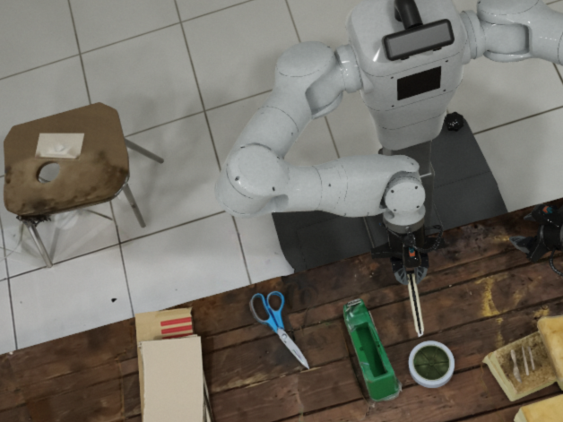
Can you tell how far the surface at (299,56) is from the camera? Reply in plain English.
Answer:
Approximately 1.64 meters.
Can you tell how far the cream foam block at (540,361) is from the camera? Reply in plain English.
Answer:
Approximately 1.74 meters.
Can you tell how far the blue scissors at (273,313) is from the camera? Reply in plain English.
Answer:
Approximately 1.94 meters.
